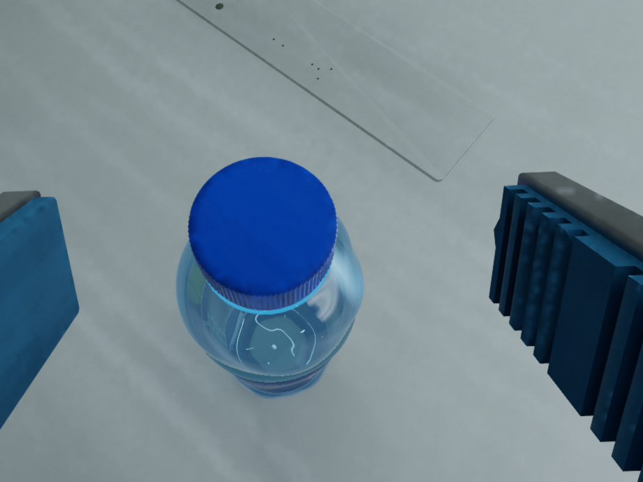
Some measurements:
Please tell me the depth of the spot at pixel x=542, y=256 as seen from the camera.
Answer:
The spot at pixel x=542, y=256 appears at a camera distance of 2.8 inches.
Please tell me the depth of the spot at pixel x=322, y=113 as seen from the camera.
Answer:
The spot at pixel x=322, y=113 appears at a camera distance of 15.6 inches.
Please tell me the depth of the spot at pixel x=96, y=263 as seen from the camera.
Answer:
The spot at pixel x=96, y=263 appears at a camera distance of 13.5 inches.
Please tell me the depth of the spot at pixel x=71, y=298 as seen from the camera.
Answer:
The spot at pixel x=71, y=298 appears at a camera distance of 3.2 inches.
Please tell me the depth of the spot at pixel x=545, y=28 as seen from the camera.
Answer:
The spot at pixel x=545, y=28 appears at a camera distance of 17.2 inches.
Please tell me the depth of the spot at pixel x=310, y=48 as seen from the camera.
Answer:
The spot at pixel x=310, y=48 appears at a camera distance of 16.4 inches.
